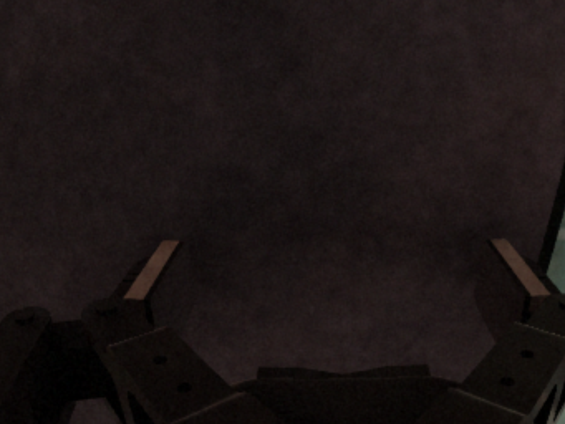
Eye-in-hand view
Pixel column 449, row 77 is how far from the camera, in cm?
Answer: 13.7 centimetres.
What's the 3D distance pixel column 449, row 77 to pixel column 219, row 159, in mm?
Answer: 70 millimetres.
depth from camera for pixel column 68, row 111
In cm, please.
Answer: 14.8 centimetres.
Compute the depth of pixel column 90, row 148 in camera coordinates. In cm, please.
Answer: 15.1 centimetres.
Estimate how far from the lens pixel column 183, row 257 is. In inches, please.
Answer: 5.7 inches.
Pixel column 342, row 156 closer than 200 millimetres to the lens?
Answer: Yes.
